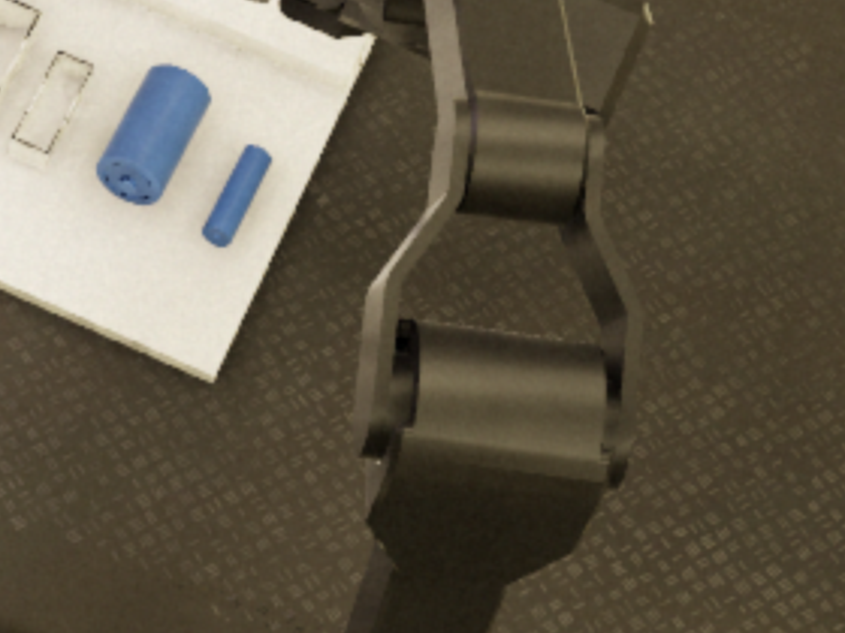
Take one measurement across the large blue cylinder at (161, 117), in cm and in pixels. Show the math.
Real size ≈ 6.6 cm
Edges: (119, 198), (187, 70)
Size in pixels = √((187 - 119)² + (198 - 70)²) = 145 px
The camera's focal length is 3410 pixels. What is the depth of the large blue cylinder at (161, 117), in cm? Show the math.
Distance = focal length × real size / size in pixels = 3410 × 6.6 / 145 = 155.2 cm
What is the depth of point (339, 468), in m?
1.49
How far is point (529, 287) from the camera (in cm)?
155.4
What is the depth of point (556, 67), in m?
1.12
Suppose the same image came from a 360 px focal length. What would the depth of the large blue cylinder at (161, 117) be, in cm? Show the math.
Distance = focal length × real size / size in pixels = 360 × 6.6 / 145 = 16.4 cm
